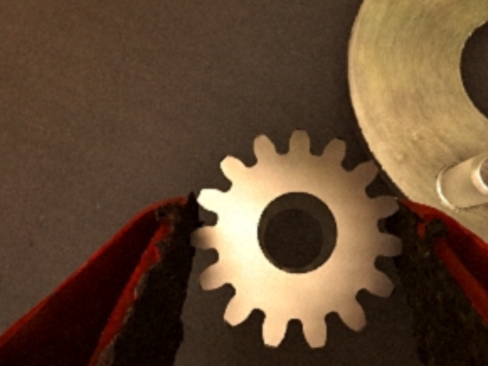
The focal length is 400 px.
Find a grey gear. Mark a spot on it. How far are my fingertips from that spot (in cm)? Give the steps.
Where the fingertips would meet: at (294, 227), depth ≈ 8.9 cm
Grey gear: at (330, 274), depth ≈ 7.5 cm
Ahead = object depth - fingertip depth = 7.5 - 8.9 = -1.4 cm
Right of the fingertips ≈ 0.6 cm
Down from the fingertips ≈ 0.6 cm
Distance = √(ahead² + right² + down²) = √((-1.4)² + 0.6² + 0.6²) = 1.6 cm
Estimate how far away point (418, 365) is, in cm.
13.4
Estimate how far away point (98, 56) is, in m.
0.162
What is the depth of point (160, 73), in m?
0.161
